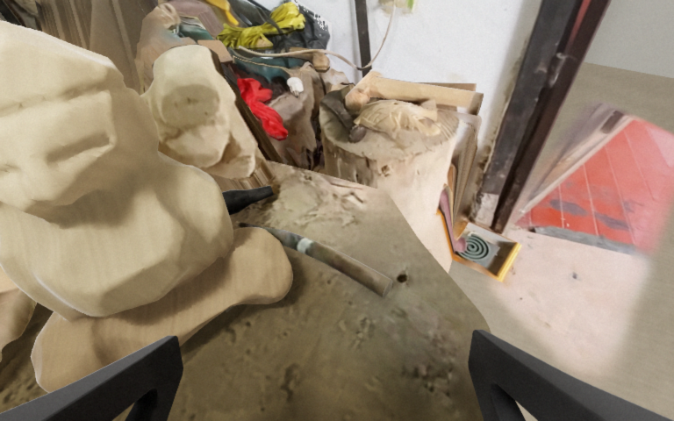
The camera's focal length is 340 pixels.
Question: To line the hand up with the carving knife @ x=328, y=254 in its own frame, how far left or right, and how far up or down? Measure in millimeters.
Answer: Left: 2 millimeters / down: 43 millimeters

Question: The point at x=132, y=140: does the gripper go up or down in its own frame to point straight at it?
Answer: Up

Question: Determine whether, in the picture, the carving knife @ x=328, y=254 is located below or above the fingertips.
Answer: Above

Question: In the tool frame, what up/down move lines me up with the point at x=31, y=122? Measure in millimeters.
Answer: Up: 65 millimeters

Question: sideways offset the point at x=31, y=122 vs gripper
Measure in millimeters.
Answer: Left: 99 millimeters

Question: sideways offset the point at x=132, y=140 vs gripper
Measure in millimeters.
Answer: Left: 85 millimeters

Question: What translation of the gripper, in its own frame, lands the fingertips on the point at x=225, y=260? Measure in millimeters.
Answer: Left: 66 millimeters / down: 25 millimeters / forward: 107 millimeters

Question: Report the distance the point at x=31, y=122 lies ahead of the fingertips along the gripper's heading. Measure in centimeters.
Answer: Approximately 3.3 centimeters

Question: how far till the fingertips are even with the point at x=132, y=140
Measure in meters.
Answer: Approximately 0.066 meters

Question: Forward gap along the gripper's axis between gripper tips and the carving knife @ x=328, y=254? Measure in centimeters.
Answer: Approximately 15.0 centimeters

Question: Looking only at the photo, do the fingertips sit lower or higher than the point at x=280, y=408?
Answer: Higher

